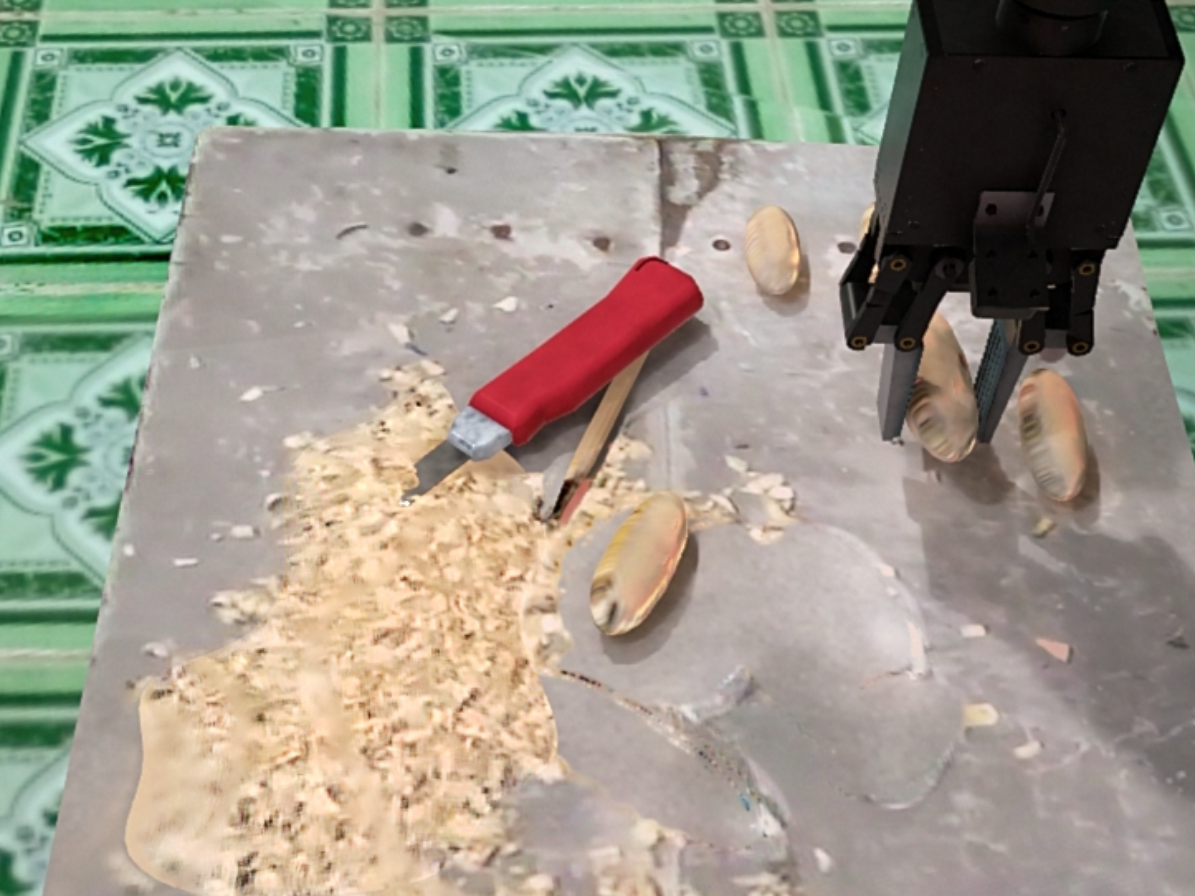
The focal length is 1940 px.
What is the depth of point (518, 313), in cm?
97.2
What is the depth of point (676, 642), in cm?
83.9
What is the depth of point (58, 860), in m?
0.772
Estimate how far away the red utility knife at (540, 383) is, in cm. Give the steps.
True size: about 3.5 cm
Edges: (521, 359), (566, 414)
Apparent size = sqrt((566 - 521)^2 + (414 - 359)^2) = 71 px
Depth = focal length * true size / apparent size = 1940 * 3.5 / 71 = 95.6 cm
